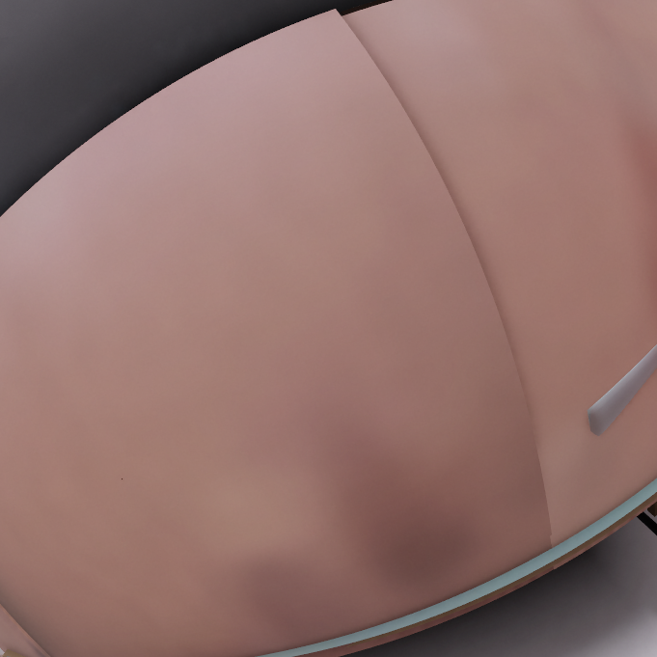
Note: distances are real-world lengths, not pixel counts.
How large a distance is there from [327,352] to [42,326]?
192mm

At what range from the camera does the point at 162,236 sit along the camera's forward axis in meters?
0.21

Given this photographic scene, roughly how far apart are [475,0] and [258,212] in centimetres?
22.0

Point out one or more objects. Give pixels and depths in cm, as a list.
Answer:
- backdrop panel (518, 207): 21.8 cm

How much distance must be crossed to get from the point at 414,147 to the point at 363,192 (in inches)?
1.65

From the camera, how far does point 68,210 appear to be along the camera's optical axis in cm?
20.5

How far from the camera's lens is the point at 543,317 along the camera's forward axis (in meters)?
0.23

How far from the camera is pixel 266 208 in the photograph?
0.692 feet

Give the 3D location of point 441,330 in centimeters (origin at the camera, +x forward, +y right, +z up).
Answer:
(22.5, 6.6, -0.1)

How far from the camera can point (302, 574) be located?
0.818 ft

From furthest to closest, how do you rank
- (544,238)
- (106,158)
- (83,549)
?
(83,549) → (544,238) → (106,158)

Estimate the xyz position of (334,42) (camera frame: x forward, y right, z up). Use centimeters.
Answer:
(19.6, 0.8, 17.4)

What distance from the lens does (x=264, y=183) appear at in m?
0.21

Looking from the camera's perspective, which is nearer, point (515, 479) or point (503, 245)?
point (503, 245)

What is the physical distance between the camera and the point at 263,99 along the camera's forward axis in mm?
201

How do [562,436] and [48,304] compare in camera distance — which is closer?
[48,304]

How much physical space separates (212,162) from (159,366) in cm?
12.6

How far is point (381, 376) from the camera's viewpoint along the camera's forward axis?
228mm
